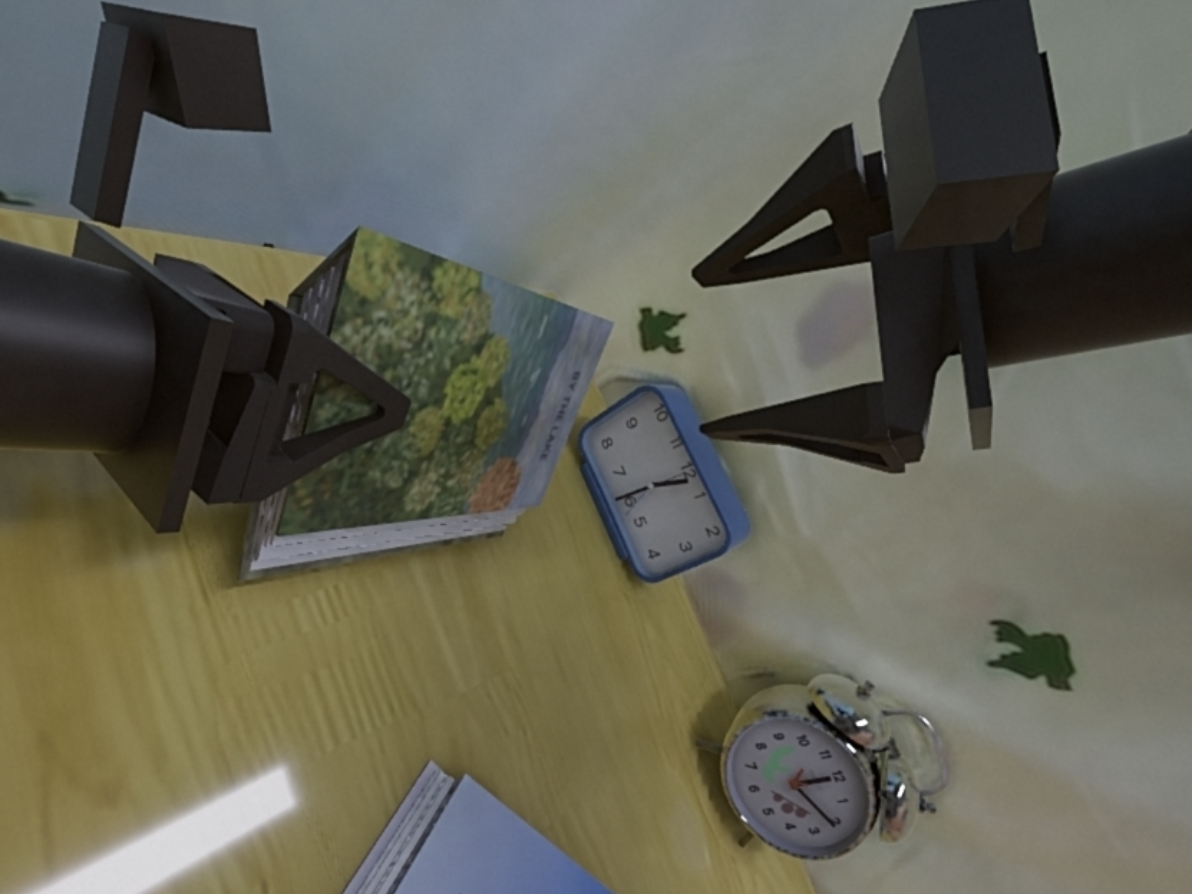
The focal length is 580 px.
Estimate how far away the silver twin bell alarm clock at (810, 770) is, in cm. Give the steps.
True size ≈ 15.2 cm
Edges: (725, 792), (940, 739)
Apparent size = √((940 − 725)² + (792 − 739)²) = 221 px
Distance from the camera = focal length × true size ÷ apparent size = 580 × 15.2 ÷ 221 = 39.9 cm
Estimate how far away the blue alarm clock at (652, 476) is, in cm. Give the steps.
True size ≈ 14.4 cm
Edges: (615, 402), (697, 565)
Apparent size = √((697 − 615)² + (565 − 402)²) = 182 px
Distance from the camera = focal length × true size ÷ apparent size = 580 × 14.4 ÷ 182 = 45.9 cm
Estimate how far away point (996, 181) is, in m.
0.115
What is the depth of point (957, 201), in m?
0.121
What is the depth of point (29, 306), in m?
0.144
